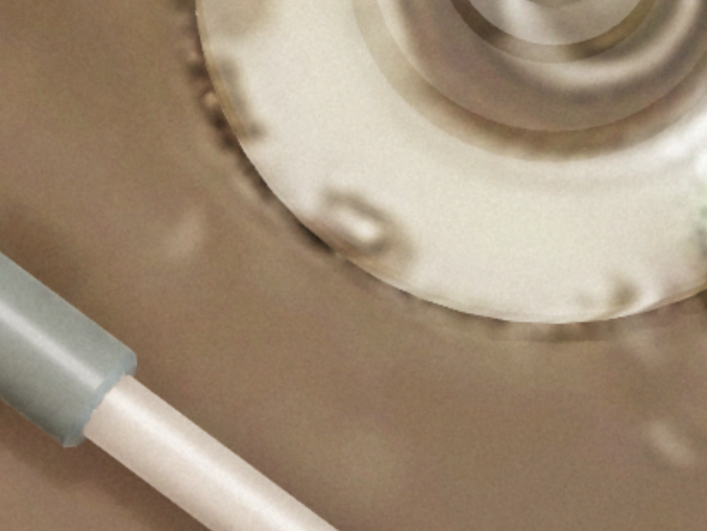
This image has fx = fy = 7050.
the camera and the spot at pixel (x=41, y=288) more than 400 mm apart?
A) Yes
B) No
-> A) Yes
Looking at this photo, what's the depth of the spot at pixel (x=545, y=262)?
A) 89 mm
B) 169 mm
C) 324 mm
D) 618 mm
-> D) 618 mm
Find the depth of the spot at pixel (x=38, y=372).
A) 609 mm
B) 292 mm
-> A) 609 mm
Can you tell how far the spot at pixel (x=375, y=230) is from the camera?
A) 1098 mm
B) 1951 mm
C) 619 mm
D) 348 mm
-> C) 619 mm
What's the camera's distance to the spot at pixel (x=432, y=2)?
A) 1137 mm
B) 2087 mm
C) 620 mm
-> C) 620 mm
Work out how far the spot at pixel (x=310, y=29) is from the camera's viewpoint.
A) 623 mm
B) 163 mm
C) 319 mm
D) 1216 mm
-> A) 623 mm
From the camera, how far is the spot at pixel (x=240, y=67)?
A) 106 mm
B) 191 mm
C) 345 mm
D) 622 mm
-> D) 622 mm
